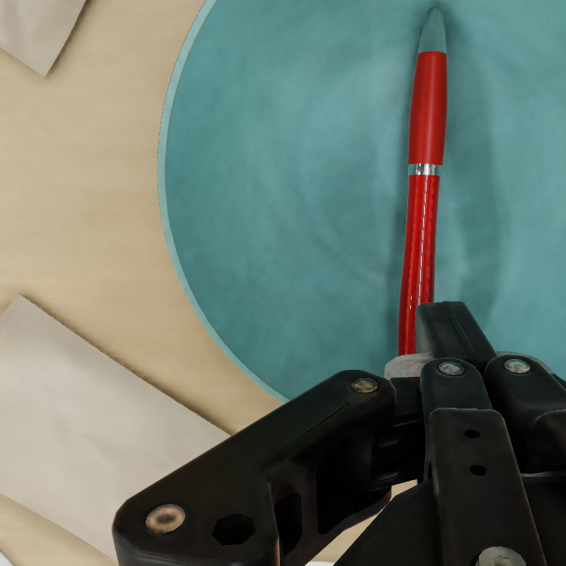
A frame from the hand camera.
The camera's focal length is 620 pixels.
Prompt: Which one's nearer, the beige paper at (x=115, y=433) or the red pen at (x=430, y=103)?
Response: The red pen.

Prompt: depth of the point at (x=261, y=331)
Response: 22.6cm.

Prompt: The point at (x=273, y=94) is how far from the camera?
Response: 22.8cm.

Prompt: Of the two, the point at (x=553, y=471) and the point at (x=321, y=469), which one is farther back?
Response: The point at (x=321, y=469).

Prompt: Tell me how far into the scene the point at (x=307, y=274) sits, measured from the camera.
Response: 25.3cm.

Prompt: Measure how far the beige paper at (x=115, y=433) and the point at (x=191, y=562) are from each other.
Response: 23.2cm.

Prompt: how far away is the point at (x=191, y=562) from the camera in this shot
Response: 7.8cm.

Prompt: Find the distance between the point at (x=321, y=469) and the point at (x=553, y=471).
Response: 4.4cm.

